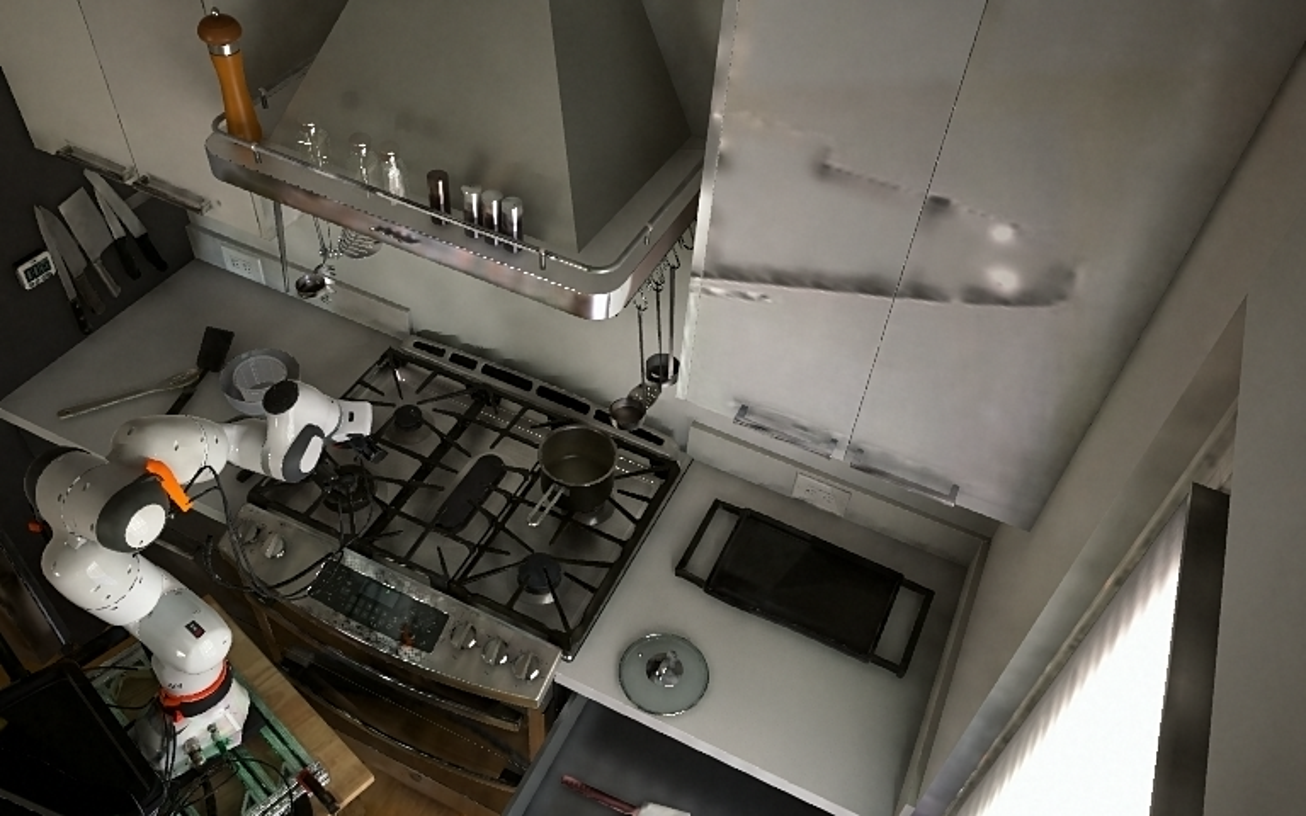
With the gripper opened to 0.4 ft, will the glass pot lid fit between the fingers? no
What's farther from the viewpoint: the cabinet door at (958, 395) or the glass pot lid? the glass pot lid
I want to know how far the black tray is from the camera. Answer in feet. 7.0 ft
